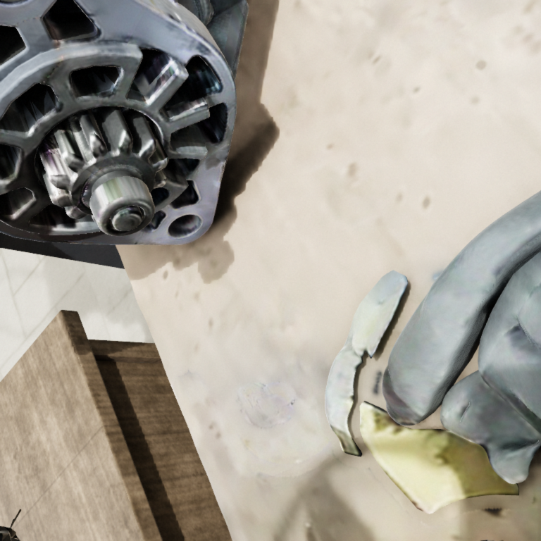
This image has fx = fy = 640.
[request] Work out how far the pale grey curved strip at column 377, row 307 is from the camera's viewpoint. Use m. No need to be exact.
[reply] The camera is 0.24 meters from the pale grey curved strip at column 377, row 307.
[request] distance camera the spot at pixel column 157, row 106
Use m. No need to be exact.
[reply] It's 0.23 meters away.
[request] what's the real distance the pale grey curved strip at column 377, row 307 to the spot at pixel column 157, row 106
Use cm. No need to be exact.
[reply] It comes to 11 centimeters.
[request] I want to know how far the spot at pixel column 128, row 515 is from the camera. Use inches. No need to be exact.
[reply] That's 25 inches.
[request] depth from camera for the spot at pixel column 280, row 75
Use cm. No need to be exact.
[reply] Looks like 30 centimeters.
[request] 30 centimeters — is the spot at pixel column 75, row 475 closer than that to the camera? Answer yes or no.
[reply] no
